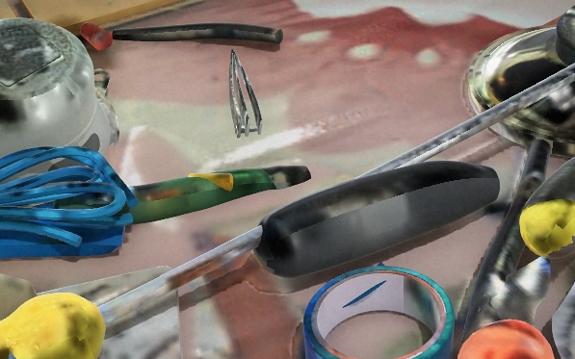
**Question:** The blue tape roll at (366,295) is how far from the camera? Measure in centimeters. Just the number.
**Answer:** 33

**Question:** How far is the spot at (550,233) from me, looking through this camera? Measure in centimeters. Just the number.
**Answer:** 31

**Question:** Can you tell how far the black yellow screwdriver at (43,323) is from the camera? Measure in centimeters. Just the number.
**Answer:** 30

**Question:** Work out how far the spot at (21,97) is from the camera's viewpoint. Measure in centimeters. Just the number.
**Answer:** 38

**Question:** What's the camera depth reading for the spot at (19,225)? Measure in centimeters. Just the number.
**Answer:** 36

